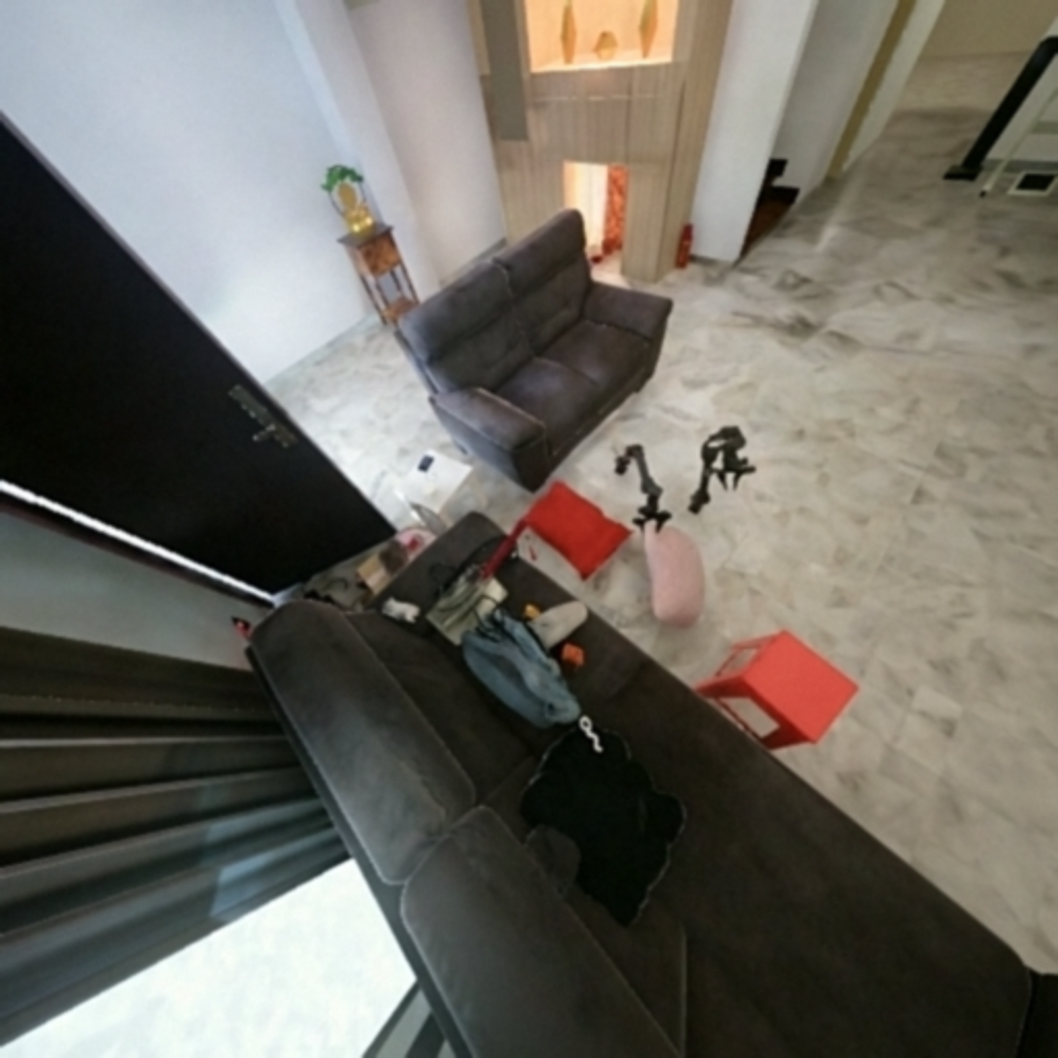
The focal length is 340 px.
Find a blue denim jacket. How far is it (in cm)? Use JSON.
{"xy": [554, 699], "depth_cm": 104.8}
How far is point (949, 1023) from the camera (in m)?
0.753
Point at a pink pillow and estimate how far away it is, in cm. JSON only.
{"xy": [668, 561], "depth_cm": 156.3}
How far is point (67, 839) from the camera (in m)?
0.578
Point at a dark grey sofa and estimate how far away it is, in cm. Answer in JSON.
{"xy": [492, 354], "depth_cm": 203.4}
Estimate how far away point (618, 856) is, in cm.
86.2
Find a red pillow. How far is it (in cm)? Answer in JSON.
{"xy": [583, 521], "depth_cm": 193.0}
